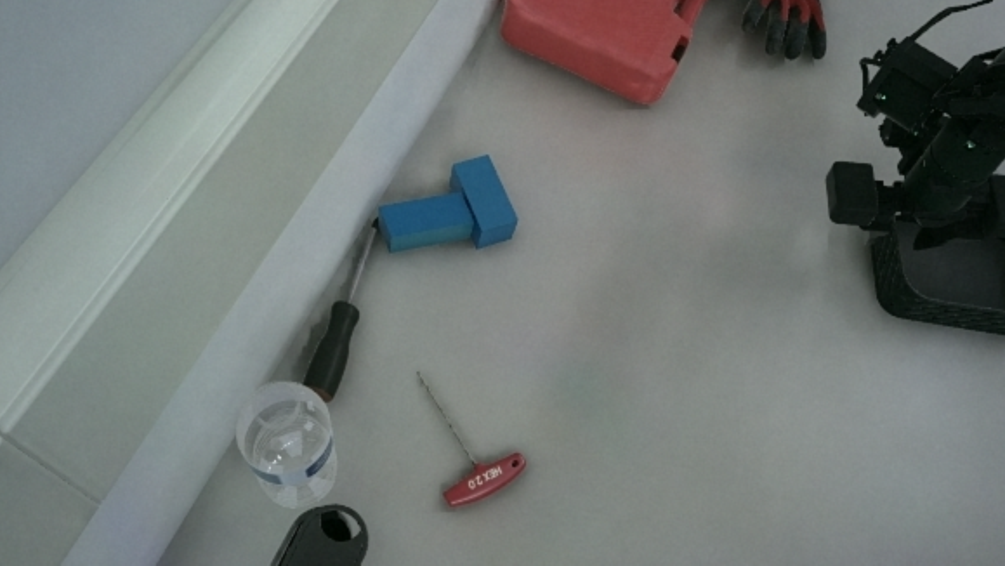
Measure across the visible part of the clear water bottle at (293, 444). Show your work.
True size ≈ 6.1 cm
Endpoints: (245, 458), (333, 434)
Size in the image = √((333 − 245)² + (458 − 434)²) = 91 px
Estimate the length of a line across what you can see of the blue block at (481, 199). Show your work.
True size ≈ 9.0 cm
Endpoints: (465, 160), (500, 242)
Size in the image = √((500 − 465)² + (242 − 160)²) = 89 px
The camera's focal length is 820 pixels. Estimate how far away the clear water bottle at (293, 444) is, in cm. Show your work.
Depth = focal length × true size / size in the image = 820 × 6.1 / 91 = 55.0 cm
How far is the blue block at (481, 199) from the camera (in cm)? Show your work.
Depth = focal length × true size / size in the image = 820 × 9.0 / 89 = 82.9 cm
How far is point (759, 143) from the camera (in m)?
0.956
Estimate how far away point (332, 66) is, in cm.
43.4
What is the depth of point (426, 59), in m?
0.773
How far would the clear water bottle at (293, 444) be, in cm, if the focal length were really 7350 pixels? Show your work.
Depth = focal length × true size / size in the image = 7350 × 6.1 / 91 = 492.7 cm
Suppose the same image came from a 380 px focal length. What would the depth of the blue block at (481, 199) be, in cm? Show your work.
Depth = focal length × true size / size in the image = 380 × 9.0 / 89 = 38.4 cm
